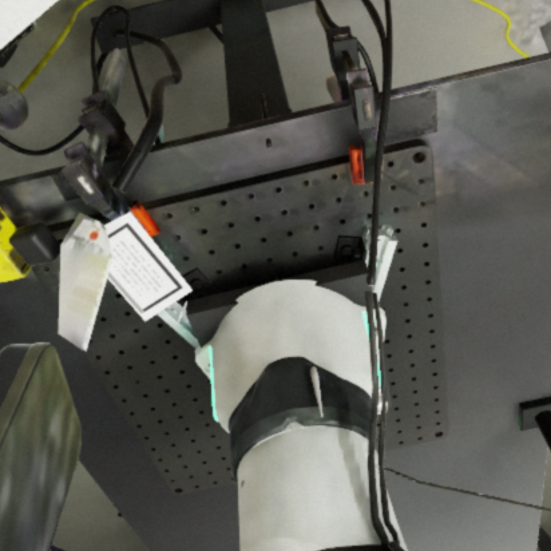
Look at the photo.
Seen from the camera, the spot at pixel x=234, y=119 lies further off than the spot at pixel x=228, y=245 by about 15 cm.
Seen from the camera, the spot at pixel x=147, y=454 lies further off than the spot at pixel x=293, y=439 by about 35 cm.
Seen from the camera, the spot at pixel x=80, y=60 lies further off than the spot at pixel x=201, y=211 by about 75 cm.
Looking through the camera, the spot at pixel x=242, y=129 is about 49 cm away.
A string stretched from the spot at pixel x=80, y=60 to the spot at pixel x=293, y=439 would measure 112 cm.
A string stretched from the spot at pixel x=201, y=211 to the spot at pixel x=228, y=245 would measure 5 cm.
